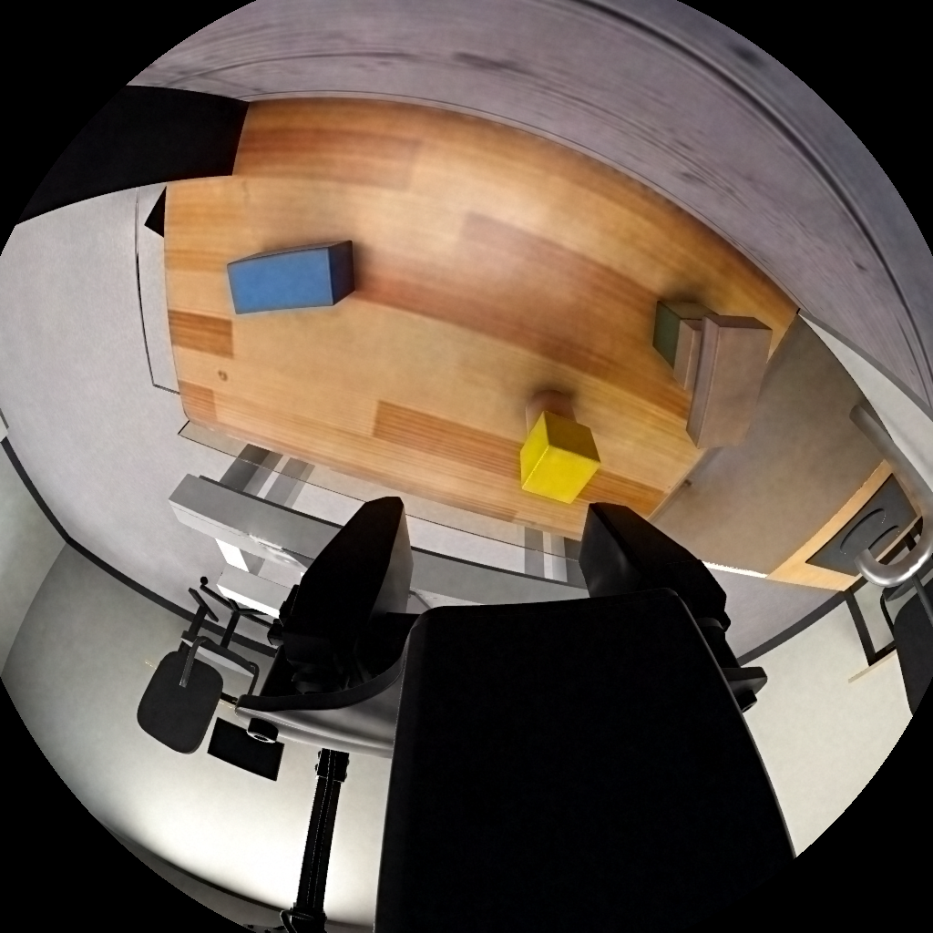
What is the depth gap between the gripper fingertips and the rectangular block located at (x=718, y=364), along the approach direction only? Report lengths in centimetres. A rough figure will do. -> 3 cm
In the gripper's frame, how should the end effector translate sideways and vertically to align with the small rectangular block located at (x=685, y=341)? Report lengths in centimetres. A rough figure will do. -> 9 cm right and 6 cm up
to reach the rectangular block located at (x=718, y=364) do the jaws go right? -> Yep
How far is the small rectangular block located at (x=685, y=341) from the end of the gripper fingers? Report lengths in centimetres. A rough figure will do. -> 12 cm
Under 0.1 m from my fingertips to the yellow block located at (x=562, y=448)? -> Yep
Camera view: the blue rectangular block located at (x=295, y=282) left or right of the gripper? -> Left
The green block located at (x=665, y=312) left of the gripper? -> Nope
